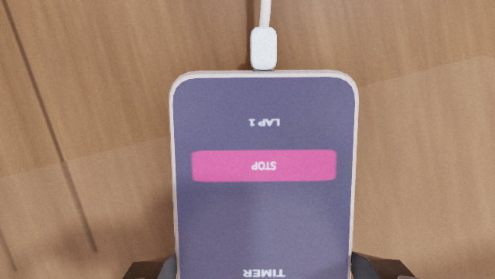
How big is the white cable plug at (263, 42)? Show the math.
True size ≈ 1.7 cm
Opposite edges: (263, 26), (263, 70)
Size in the image = 70 − 26 = 44 px
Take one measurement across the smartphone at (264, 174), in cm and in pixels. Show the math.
True size ≈ 7.5 cm
Opposite edges: (171, 174), (355, 174)
Size in the image = 355 − 171 = 184 px
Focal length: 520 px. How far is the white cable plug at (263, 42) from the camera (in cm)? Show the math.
Distance = focal length × true size ÷ size in the image = 520 × 1.7 ÷ 44 = 20.1 cm
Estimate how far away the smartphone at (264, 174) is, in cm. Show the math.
Distance = focal length × true size ÷ size in the image = 520 × 7.5 ÷ 184 = 21.2 cm
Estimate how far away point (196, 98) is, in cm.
20.4
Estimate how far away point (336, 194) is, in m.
0.214
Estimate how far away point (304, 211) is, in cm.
21.5
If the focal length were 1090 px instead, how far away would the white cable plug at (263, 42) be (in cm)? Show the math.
Distance = focal length × true size ÷ size in the image = 1090 × 1.7 ÷ 44 = 42.1 cm
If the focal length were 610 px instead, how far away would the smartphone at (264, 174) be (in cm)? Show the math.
Distance = focal length × true size ÷ size in the image = 610 × 7.5 ÷ 184 = 24.9 cm
